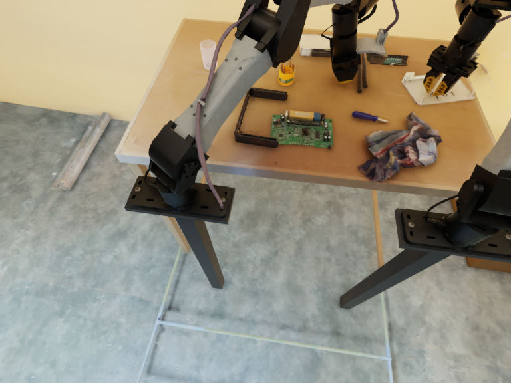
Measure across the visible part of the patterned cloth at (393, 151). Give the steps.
True size ≈ 19.6 cm
Edges: (358, 169), (435, 130)
Apparent size = √((435 − 358)² + (169 − 130)²) = 86 px
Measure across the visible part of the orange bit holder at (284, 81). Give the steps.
True size ≈ 5.3 cm
Edges: (284, 85), (287, 65)
Apparent size = √((287 − 284)² + (85 − 65)²) = 20 px
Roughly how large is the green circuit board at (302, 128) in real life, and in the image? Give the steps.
True size ≈ 14.9 cm
Edges: (271, 125), (332, 131)
Apparent size = √((332 − 271)² + (131 − 125)²) = 61 px
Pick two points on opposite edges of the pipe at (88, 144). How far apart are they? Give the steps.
True size ≈ 50.8 cm
Edges: (62, 189), (108, 113)
Apparent size = √((108 − 62)² + (189 − 113)²) = 89 px
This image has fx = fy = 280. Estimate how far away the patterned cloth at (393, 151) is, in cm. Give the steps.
Depth = focal length × true size / apparent size = 280 × 19.6 / 86 = 63.8 cm
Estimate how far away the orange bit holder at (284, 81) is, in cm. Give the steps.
Depth = focal length × true size / apparent size = 280 × 5.3 / 20 = 74.2 cm
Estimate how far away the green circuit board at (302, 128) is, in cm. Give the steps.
Depth = focal length × true size / apparent size = 280 × 14.9 / 61 = 68.4 cm
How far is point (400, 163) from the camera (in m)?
0.609
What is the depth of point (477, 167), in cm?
45.7
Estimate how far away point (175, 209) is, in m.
0.542
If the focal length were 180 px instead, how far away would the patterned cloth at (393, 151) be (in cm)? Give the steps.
Depth = focal length × true size / apparent size = 180 × 19.6 / 86 = 41.0 cm
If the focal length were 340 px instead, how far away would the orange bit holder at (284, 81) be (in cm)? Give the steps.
Depth = focal length × true size / apparent size = 340 × 5.3 / 20 = 90.1 cm
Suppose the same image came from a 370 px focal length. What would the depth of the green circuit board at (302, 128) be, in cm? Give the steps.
Depth = focal length × true size / apparent size = 370 × 14.9 / 61 = 90.4 cm
